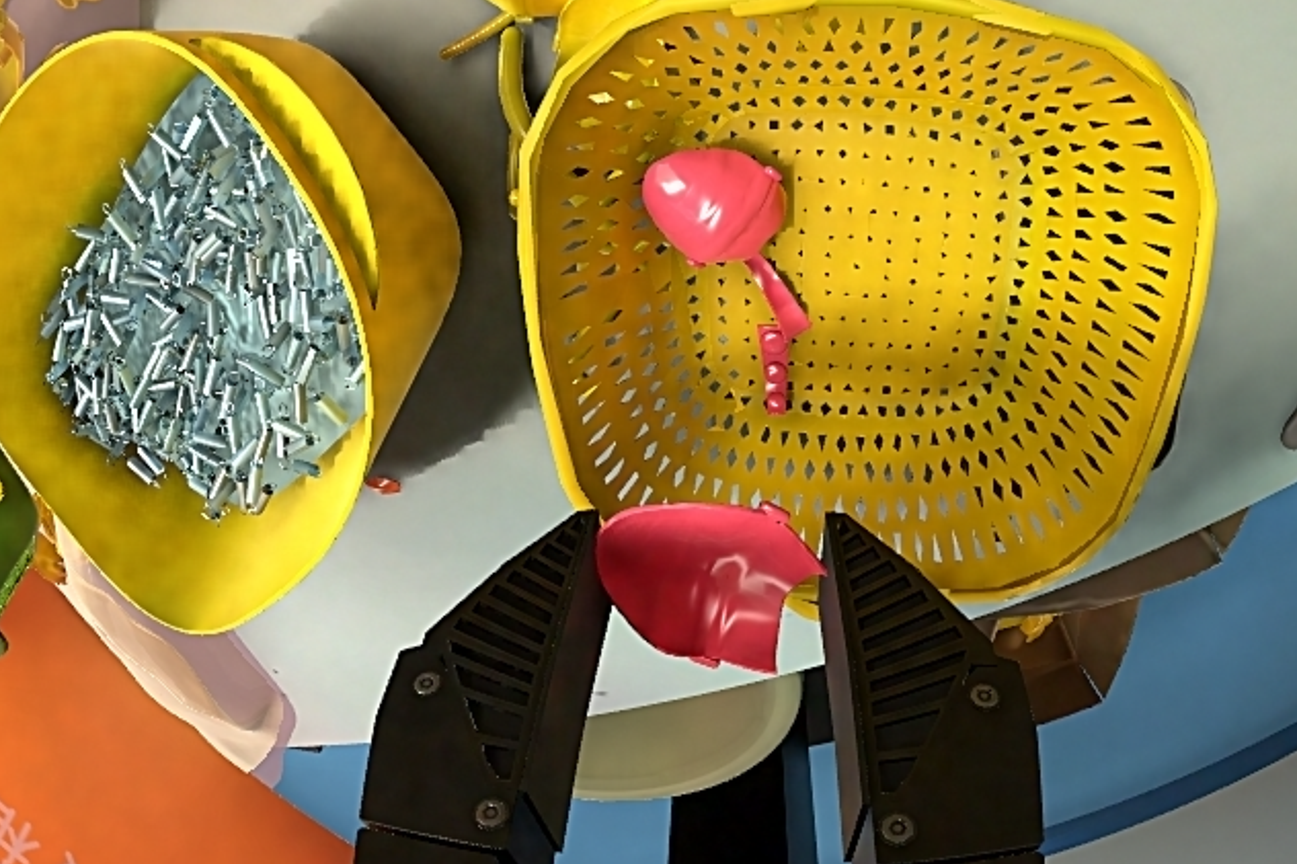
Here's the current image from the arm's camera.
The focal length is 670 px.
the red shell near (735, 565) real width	4.2 cm
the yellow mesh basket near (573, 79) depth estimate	13.1 cm
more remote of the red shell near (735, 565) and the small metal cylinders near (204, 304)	the small metal cylinders
